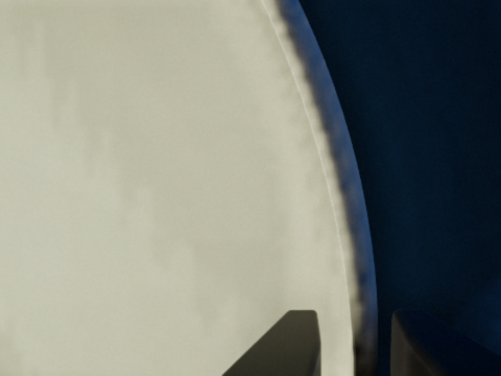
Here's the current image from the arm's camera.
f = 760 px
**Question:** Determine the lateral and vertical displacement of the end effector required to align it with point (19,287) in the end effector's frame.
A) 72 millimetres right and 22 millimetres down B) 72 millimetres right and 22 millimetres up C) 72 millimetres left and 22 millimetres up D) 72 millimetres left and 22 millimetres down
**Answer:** D)

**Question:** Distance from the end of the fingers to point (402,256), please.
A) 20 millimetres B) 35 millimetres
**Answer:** A)

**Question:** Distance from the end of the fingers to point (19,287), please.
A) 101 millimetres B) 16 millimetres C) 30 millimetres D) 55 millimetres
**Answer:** A)

